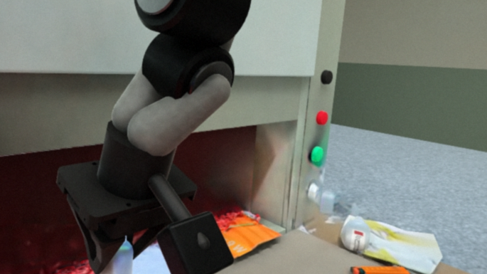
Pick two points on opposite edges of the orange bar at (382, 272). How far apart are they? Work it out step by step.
Physical size ≈ 8.5 cm
Endpoints: (350, 272), (409, 272)
Size in the image = 409 - 350 = 59 px
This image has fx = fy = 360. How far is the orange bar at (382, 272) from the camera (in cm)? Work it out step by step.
Depth = focal length · physical size / size in the image = 360 · 8.5 / 59 = 51.9 cm
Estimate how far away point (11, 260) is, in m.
0.429
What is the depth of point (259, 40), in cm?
50.1
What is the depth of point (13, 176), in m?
0.412
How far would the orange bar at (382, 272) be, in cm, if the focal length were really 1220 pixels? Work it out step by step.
Depth = focal length · physical size / size in the image = 1220 · 8.5 / 59 = 175.8 cm
